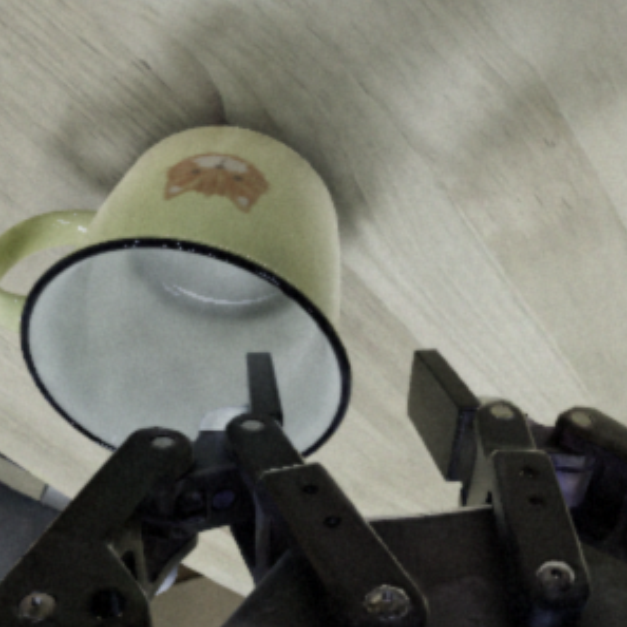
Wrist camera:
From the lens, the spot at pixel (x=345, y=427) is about 0.309 metres away.
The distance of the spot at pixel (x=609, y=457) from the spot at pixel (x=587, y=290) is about 0.143 metres.
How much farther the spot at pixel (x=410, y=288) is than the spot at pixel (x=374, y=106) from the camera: 0.050 metres.
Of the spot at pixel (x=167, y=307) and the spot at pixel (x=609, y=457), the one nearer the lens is the spot at pixel (x=609, y=457).
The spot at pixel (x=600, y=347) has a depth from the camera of 0.264 metres.
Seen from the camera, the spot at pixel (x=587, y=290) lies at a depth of 0.243 metres.
